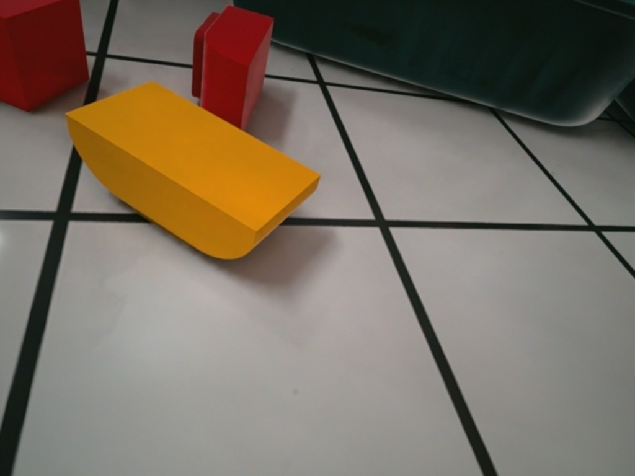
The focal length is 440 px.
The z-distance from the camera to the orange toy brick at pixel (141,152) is 11.5 cm.
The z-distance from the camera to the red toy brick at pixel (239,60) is 14.7 cm.
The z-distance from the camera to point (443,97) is 24.6 cm.
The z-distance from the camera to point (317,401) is 10.5 cm.
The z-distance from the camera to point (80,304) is 10.8 cm.
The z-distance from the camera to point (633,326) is 15.1 cm.
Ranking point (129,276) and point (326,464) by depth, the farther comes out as point (129,276).
